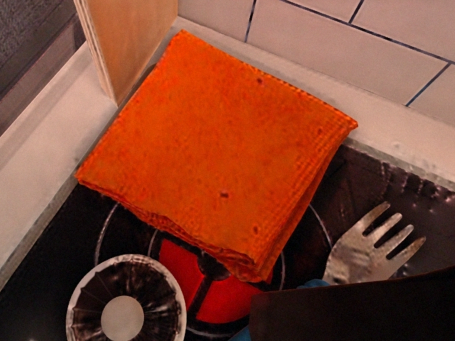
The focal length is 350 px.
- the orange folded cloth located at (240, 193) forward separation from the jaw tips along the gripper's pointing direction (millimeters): 72
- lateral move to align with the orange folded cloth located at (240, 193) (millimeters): 44 to the right
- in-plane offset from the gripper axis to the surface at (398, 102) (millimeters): 139 to the right, then 32 up
